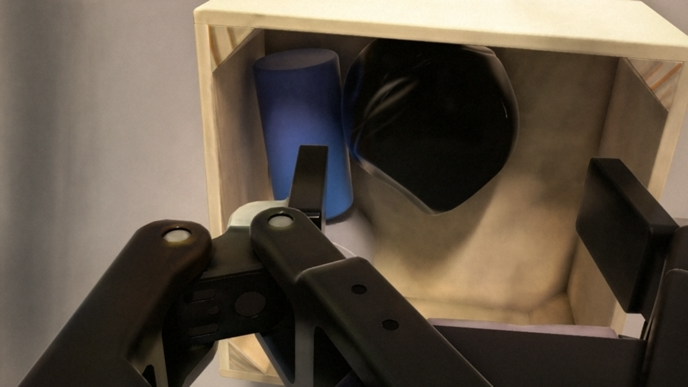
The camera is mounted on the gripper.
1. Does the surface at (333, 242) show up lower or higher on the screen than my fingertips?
Lower
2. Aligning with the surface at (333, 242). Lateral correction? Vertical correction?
Left 3.3 cm, then down 3.9 cm
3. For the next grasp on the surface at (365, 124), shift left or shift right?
Left
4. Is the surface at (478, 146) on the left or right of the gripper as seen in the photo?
Right
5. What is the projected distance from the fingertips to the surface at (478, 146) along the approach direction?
2.3 cm
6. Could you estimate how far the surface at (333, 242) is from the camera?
21.6 cm
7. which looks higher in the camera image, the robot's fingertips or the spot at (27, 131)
The spot at (27, 131)
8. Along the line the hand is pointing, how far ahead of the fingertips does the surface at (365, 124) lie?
2.5 cm
